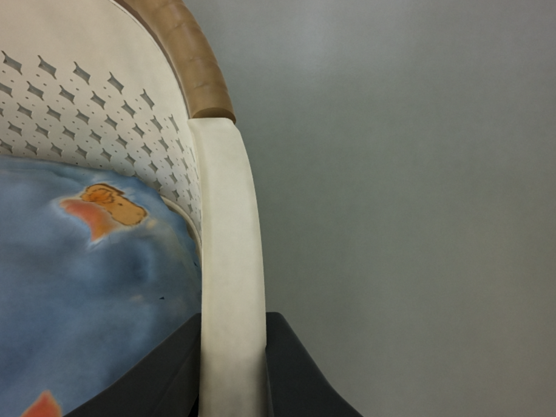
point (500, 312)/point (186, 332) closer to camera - Point (186, 332)
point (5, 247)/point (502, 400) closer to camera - Point (5, 247)
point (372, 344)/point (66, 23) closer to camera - Point (66, 23)
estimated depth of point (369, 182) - 30.8 centimeters
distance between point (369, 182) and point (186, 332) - 25.2 centimeters
